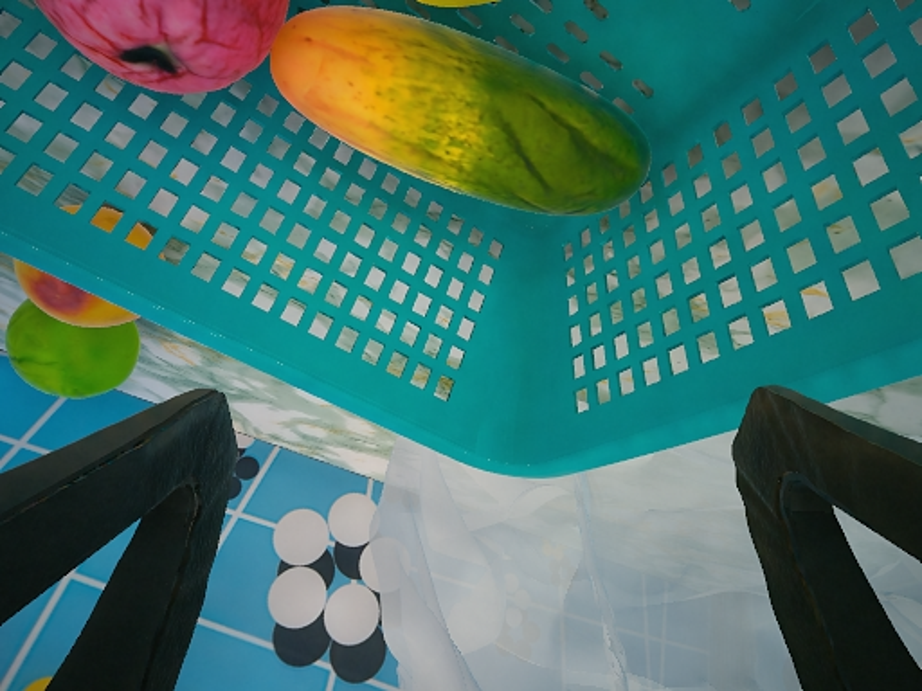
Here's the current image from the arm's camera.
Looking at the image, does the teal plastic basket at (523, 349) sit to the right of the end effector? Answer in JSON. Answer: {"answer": true}
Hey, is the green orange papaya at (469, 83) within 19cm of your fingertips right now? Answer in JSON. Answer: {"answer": true}
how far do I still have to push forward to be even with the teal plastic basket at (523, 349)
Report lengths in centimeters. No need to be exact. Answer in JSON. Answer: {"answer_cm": 13}
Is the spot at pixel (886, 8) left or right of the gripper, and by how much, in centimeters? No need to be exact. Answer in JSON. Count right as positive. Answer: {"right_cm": 11}
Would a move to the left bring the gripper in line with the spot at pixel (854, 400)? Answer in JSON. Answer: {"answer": false}
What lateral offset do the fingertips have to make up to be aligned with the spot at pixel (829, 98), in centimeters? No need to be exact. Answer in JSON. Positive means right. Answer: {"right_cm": 12}
